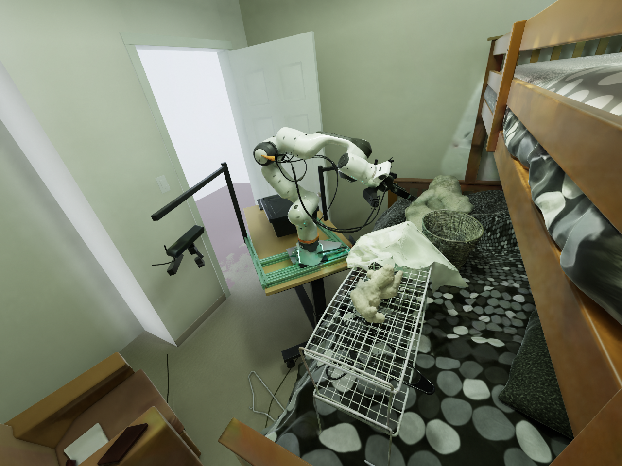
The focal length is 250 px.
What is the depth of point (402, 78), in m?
1.926
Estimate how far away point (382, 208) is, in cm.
253.8
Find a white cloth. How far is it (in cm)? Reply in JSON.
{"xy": [406, 238], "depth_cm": 90.7}
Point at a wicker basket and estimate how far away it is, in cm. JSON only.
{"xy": [466, 251], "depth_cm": 121.4}
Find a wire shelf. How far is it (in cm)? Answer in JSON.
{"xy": [394, 391], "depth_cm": 54.2}
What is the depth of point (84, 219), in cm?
159.8
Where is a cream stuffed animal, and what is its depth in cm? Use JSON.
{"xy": [367, 295], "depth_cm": 70.5}
